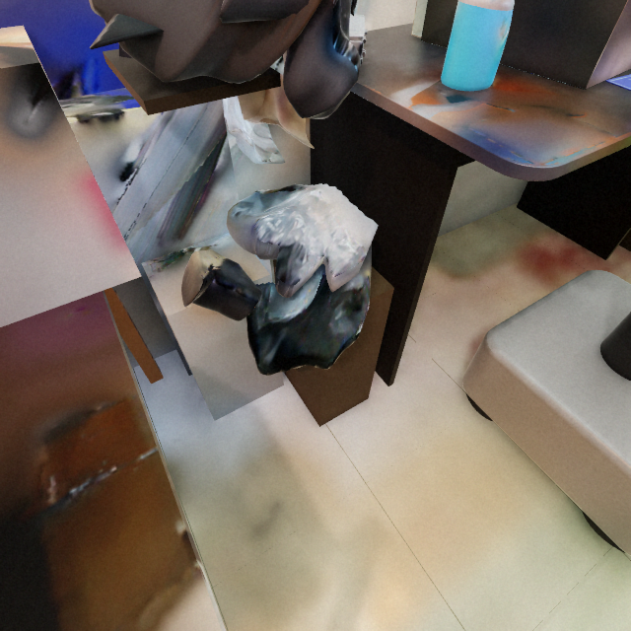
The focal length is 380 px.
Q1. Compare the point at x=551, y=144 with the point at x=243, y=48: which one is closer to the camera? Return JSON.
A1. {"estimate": "point at x=243, y=48"}

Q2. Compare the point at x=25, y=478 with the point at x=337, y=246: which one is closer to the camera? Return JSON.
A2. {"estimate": "point at x=25, y=478"}

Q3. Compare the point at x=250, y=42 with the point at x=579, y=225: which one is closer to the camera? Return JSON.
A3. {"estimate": "point at x=250, y=42"}

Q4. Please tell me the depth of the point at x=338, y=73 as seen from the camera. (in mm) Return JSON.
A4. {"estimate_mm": 436}

